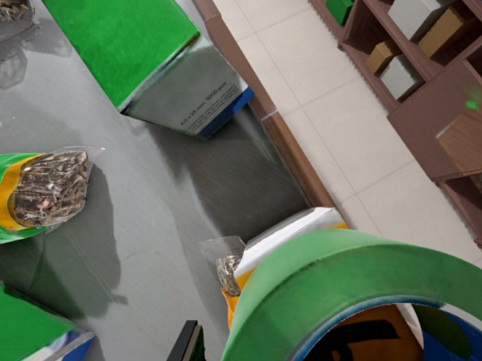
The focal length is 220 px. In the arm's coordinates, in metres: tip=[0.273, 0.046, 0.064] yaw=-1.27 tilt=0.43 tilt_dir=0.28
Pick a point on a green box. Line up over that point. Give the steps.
Green box: at (162, 44)
Spot straight below the gripper: (258, 324)
Gap right in the picture ~ -0.055 m
Gap up in the picture ~ 0.144 m
Picture right, in the arm's axes = (cos(yaw), sin(yaw)) = (cos(-1.27), sin(-1.27)) = (0.296, -0.955)
Picture up, in the arm's axes = (-sin(yaw), cos(yaw)) = (0.955, 0.296)
Move = gap right * picture right + gap up * picture up = -0.055 * (0.296, -0.955) + 0.144 * (0.955, 0.296) = (0.121, 0.095) m
New position = tip + move = (0.273, 0.046) + (0.121, 0.095) = (0.394, 0.141) m
Length of the move = sqrt(0.121**2 + 0.095**2) = 0.154 m
Lined up before moving (within 0.02 m)? 0.154 >= 0.02, so no
